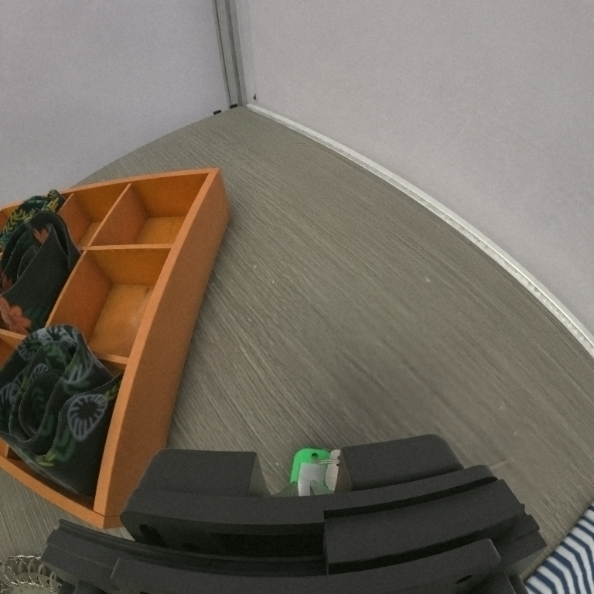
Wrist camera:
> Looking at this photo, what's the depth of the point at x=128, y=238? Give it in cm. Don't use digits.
twenty-four centimetres
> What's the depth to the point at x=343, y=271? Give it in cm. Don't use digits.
twenty-three centimetres
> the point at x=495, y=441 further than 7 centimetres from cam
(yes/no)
yes
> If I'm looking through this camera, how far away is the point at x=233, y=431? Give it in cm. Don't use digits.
sixteen centimetres
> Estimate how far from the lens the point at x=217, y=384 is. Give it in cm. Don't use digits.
eighteen centimetres
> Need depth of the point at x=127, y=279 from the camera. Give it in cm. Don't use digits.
twenty-two centimetres
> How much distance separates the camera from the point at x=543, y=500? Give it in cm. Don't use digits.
twelve centimetres
